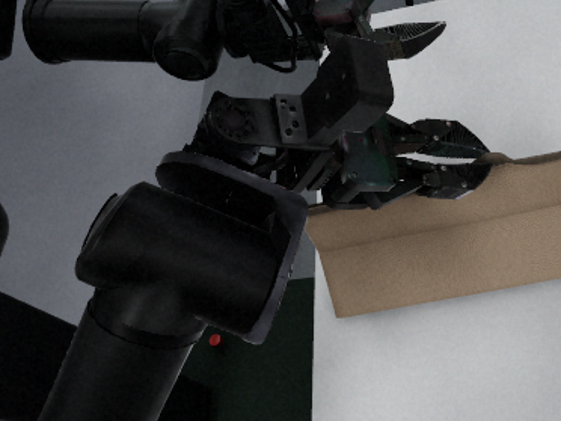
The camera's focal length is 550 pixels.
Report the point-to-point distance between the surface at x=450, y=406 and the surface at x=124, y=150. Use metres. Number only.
1.850

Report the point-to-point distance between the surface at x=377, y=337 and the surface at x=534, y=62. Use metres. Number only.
0.456

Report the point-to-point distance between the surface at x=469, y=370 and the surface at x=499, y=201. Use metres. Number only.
0.190

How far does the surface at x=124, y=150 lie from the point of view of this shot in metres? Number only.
2.211

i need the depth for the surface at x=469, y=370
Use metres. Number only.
0.578

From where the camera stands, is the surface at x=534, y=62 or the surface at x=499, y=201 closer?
surface at x=499, y=201

